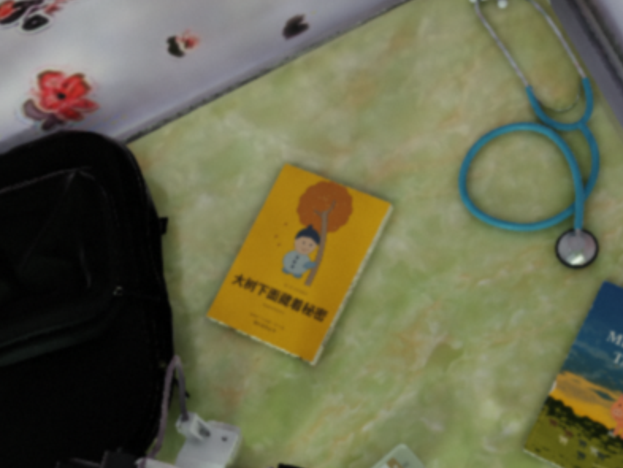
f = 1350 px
distance camera to the yellow book at (336, 241)	1.55 m
lens-to-blue stethoscope at (579, 246) distance	1.48 m
the spot at (542, 75) camera distance	1.58 m
